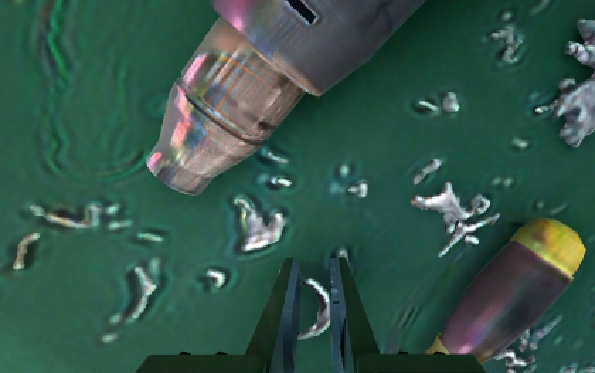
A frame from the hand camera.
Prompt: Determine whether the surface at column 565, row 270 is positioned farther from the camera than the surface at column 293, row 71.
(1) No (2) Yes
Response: 2

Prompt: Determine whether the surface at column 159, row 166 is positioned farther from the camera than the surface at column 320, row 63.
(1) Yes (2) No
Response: 1

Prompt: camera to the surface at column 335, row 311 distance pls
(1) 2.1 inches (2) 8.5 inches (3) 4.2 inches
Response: 3

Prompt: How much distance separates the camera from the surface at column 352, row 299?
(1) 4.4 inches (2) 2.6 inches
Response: 1

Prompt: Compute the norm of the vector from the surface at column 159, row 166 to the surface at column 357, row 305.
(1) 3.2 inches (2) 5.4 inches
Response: 1

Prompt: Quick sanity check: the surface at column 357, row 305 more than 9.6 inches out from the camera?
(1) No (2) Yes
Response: 1

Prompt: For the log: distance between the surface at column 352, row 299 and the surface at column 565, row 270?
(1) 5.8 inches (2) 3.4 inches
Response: 2

